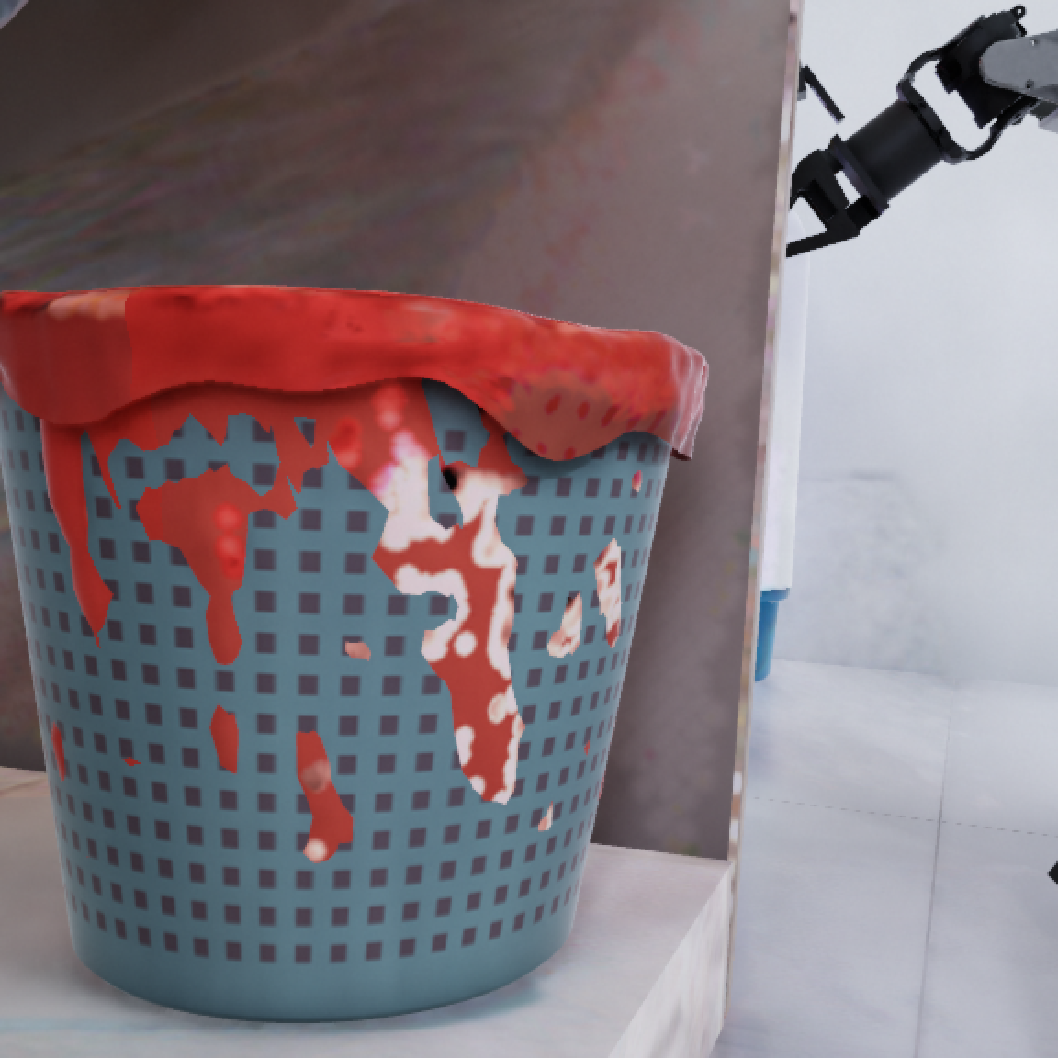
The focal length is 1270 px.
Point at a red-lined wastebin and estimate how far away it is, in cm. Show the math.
Position in the image: (362, 496)
Opposite edges: (331, 288), (331, 1023)
Apparent span = 1023 − 288 = 735 px
Actual span ≈ 23.9 cm
Distance = focal length × actual span ÷ apparent span = 1270 × 23.9 ÷ 735 = 41.3 cm
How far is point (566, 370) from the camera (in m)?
0.395
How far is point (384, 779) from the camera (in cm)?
40.8
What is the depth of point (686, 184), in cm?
61.7
